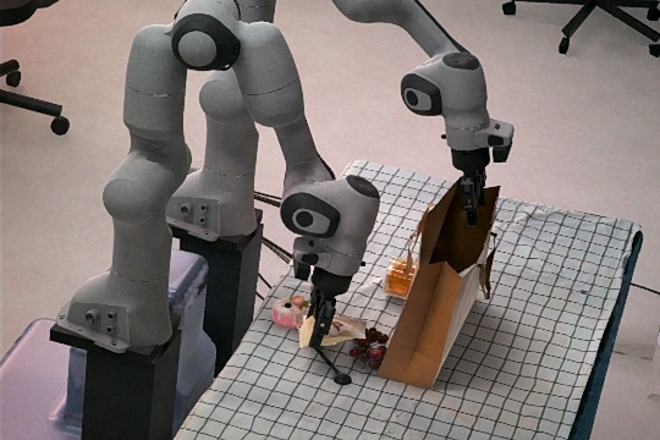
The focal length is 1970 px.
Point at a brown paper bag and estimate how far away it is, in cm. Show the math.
Position in the image: (458, 243)
Edge pixels: (402, 272), (490, 293)
Size in the image = sqrt((490 - 402)^2 + (293 - 272)^2) = 90 px
Physical size: about 18.5 cm
Depth = focal length * physical size / size in the image = 1970 * 18.5 / 90 = 404.9 cm
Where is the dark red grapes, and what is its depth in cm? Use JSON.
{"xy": [357, 351], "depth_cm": 384.7}
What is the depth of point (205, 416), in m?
3.619
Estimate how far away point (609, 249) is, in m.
4.416
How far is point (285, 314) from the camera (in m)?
3.916
